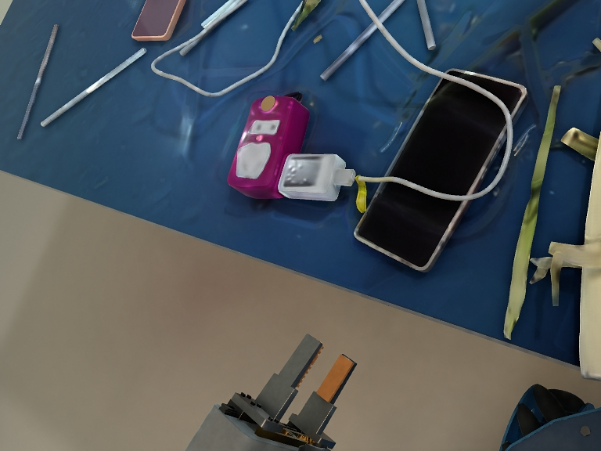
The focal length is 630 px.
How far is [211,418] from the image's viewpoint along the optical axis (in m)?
0.456

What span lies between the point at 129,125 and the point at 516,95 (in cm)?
48.6

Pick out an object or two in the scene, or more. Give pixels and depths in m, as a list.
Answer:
- white charger (329, 171): 0.553 m
- long thin rod (362, 36): 0.613 m
- white charging cable (418, 63): 0.530 m
- magenta rounded box (268, 131): 0.603 m
- thin green leaf strip (527, 232): 0.459 m
- phone (163, 14): 0.813 m

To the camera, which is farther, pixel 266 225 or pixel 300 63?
pixel 300 63

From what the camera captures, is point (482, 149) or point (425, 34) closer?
point (482, 149)

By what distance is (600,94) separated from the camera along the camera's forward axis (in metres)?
0.470

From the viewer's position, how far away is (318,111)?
62.1 centimetres

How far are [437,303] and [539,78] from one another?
0.197 metres

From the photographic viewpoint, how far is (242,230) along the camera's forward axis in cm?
62.2

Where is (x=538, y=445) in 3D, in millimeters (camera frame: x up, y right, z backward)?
(-284, 308, -813)

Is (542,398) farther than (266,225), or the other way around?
(542,398)

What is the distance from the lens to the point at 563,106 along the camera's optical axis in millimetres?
483

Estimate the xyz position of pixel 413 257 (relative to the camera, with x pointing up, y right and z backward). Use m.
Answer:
(-0.025, 0.090, -0.498)

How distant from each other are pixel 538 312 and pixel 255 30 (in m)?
0.453

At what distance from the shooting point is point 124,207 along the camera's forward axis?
73.8 centimetres

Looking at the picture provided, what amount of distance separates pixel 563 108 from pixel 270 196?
26.8 cm

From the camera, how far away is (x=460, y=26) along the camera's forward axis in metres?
0.562

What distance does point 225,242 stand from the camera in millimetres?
629
